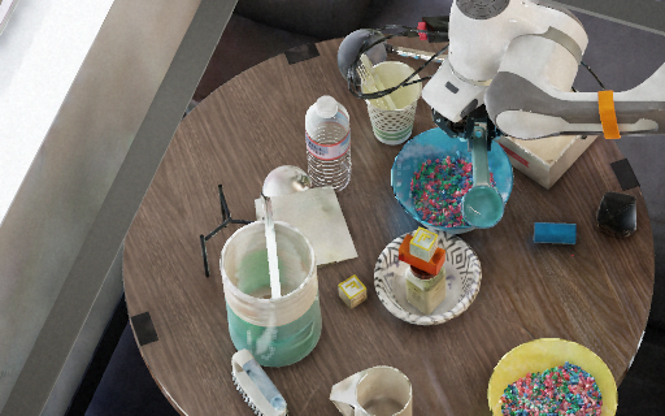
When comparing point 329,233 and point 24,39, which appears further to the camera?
point 24,39

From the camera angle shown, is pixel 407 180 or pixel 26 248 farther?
pixel 26 248

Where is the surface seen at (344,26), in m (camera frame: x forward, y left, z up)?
(4.374, -0.023, 0.336)

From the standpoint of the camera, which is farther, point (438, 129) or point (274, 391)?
point (438, 129)

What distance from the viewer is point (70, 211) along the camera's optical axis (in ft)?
13.12

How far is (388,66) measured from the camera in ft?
11.33

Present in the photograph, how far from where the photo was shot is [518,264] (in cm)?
339.6

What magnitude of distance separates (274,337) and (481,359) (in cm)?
30.1

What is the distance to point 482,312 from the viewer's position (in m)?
3.36

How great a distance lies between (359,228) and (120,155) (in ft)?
2.82

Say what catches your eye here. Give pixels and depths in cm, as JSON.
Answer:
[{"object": "blue cylinder", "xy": [568, 234], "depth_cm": 338.8}, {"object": "scrubbing brush", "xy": [246, 369], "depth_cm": 324.6}, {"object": "pebbles", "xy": [448, 209], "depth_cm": 343.5}, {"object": "teal scoop", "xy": [489, 209], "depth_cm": 333.4}, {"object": "blue bowl", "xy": [399, 176], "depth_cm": 341.9}, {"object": "yellow bowl", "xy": [526, 352], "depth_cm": 326.0}]

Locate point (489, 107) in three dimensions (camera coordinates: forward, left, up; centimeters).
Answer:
(301.5, -20.0, 12.9)

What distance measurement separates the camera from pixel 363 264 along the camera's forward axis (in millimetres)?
3402

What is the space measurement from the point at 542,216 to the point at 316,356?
39.9 cm

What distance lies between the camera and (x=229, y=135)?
3.52 meters

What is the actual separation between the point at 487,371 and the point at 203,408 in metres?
0.40

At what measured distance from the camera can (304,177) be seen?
3.17 m

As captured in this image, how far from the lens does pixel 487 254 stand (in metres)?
3.41
